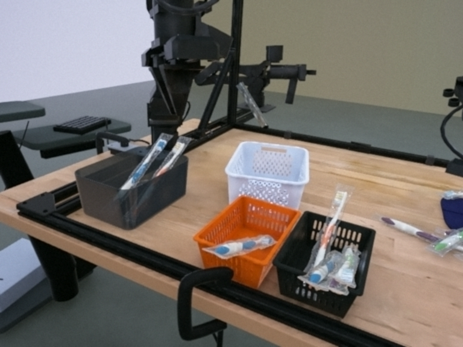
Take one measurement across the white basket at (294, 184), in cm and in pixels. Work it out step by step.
True span ≈ 14.8 cm
Edges: (225, 171), (308, 178)
Span in pixels = √((308 - 225)² + (178 - 171)²) = 83 px
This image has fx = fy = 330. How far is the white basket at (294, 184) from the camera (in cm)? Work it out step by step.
Distance = focal length × true span / span in pixels = 330 × 14.8 / 83 = 58.8 cm
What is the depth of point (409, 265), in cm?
51.9
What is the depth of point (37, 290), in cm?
135.8
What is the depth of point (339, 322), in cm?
38.4
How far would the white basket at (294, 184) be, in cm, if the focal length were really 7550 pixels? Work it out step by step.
Distance = focal length × true span / span in pixels = 7550 × 14.8 / 83 = 1346.3 cm
